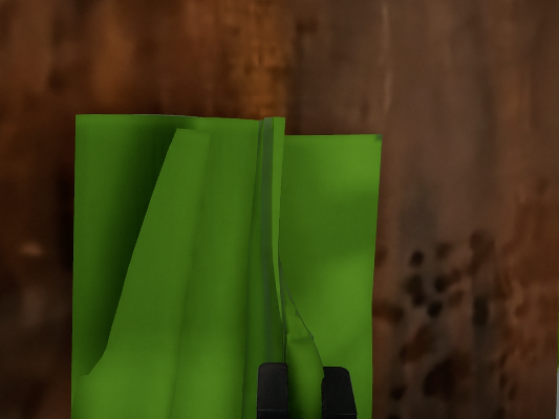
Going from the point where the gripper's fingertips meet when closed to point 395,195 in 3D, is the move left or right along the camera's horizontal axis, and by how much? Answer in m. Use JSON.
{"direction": "right", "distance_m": 0.046}

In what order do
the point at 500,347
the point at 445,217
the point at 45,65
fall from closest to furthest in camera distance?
the point at 45,65 < the point at 445,217 < the point at 500,347

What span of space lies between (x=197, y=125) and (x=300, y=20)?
0.062 m

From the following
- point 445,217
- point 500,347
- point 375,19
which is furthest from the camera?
point 500,347

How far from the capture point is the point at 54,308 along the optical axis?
20.0 cm

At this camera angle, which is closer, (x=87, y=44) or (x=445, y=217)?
(x=87, y=44)

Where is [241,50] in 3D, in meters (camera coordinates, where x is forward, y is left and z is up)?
(0.222, 0.014, 0.061)

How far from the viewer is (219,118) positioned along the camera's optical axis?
0.701ft

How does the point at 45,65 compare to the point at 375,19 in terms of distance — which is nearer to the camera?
the point at 45,65

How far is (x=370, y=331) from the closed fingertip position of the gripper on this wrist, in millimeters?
102

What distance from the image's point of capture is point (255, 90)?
22.6 cm

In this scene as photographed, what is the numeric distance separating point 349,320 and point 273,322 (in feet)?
0.249

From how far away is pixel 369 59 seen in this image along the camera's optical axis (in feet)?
0.811

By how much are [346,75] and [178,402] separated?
14.6cm

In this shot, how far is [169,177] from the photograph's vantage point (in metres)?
0.209

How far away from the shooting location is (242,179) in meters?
0.216

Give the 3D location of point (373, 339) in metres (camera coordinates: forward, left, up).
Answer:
(0.261, -0.043, -0.059)

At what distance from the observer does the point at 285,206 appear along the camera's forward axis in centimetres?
23.2

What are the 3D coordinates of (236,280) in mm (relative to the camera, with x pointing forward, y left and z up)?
(216, 16, -26)

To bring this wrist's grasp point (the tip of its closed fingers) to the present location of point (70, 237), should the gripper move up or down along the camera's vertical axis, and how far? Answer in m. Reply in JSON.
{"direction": "up", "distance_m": 0.040}

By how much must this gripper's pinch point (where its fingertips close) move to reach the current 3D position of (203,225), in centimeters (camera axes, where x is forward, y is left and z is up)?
(5.5, 3.4, 4.3)

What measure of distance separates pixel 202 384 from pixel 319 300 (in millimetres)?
59

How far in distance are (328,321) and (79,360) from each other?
0.100m

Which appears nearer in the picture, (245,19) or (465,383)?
(245,19)

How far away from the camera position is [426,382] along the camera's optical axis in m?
0.277

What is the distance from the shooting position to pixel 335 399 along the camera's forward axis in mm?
143

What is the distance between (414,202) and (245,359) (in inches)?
4.22
